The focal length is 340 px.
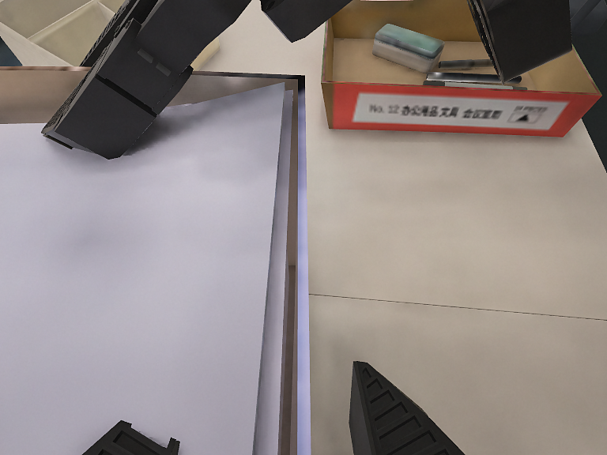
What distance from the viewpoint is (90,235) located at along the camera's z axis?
0.413ft

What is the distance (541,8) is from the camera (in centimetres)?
13.1

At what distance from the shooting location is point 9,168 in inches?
6.24

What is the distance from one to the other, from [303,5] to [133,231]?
9.5 cm

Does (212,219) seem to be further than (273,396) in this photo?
Yes

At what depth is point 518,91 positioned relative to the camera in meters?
0.41

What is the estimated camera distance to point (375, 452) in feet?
0.26

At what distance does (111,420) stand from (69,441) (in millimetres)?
11

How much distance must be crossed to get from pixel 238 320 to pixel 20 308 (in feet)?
0.25

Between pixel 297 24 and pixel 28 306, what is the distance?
0.420ft

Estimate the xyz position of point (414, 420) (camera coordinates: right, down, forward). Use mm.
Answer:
(29, 50, 88)

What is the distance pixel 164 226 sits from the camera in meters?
0.12

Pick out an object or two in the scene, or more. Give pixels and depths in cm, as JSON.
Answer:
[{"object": "teal-topped rectangular block", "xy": [420, 53], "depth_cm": 50.5}, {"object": "dark pen", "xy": [459, 65], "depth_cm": 52.8}]

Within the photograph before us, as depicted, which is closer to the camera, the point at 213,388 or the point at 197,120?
the point at 213,388

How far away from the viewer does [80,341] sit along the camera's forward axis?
0.10 metres

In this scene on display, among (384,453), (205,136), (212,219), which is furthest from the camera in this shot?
(205,136)

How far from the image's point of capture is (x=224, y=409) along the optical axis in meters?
0.08

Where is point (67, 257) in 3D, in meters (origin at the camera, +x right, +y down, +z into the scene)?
(-0.084, 0.011, 0.122)
